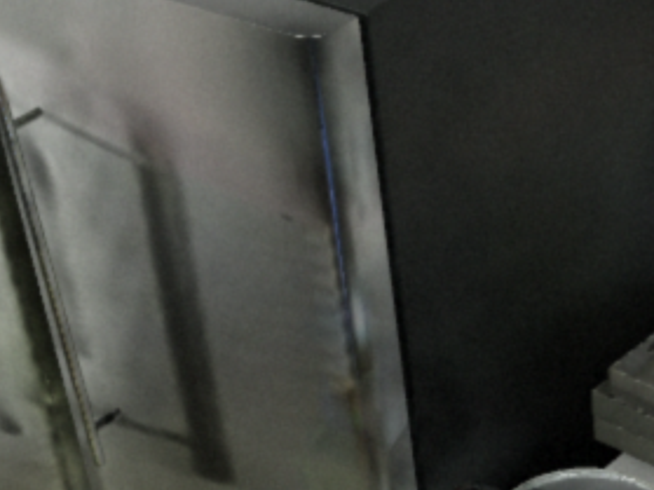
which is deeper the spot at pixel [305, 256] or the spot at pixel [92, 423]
the spot at pixel [92, 423]
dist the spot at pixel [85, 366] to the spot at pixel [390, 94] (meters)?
about 0.91 meters
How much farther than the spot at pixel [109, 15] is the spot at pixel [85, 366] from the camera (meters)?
about 0.56 meters
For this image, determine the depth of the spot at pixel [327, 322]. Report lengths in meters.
about 2.20 meters
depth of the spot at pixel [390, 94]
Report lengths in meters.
about 2.08 meters
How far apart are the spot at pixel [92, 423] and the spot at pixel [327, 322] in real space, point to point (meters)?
about 0.64 meters
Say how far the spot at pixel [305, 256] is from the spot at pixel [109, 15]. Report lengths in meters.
about 0.40 meters
